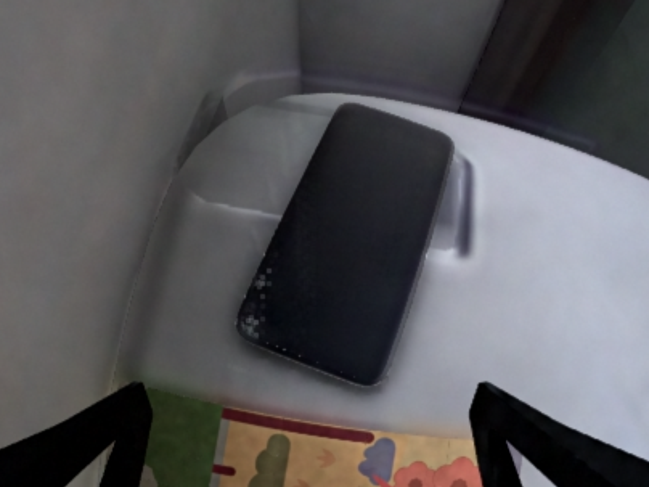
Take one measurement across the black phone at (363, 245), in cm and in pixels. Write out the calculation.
Physical span ≈ 8.3 cm
Edges: (283, 215), (422, 267)
Span in pixels = √((422 - 283)² + (267 - 215)²) = 148 px
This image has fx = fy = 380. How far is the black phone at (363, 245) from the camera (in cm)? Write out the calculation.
Depth = focal length × physical span / span in pixels = 380 × 8.3 / 148 = 21.3 cm
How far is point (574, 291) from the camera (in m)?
0.212
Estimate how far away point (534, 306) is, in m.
0.209
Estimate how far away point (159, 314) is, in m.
0.206
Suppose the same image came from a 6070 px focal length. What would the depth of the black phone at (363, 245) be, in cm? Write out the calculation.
Depth = focal length × physical span / span in pixels = 6070 × 8.3 / 148 = 340.4 cm
